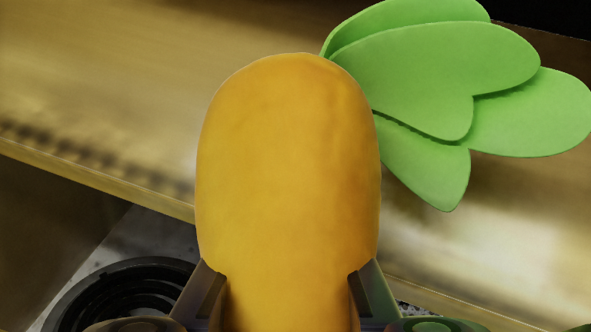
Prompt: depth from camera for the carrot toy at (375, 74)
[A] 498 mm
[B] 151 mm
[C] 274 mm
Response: B

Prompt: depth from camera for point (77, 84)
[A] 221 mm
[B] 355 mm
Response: A

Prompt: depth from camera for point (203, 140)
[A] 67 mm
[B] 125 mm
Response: B

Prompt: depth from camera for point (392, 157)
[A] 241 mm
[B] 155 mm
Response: B

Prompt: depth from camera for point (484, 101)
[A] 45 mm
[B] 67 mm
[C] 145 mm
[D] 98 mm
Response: C

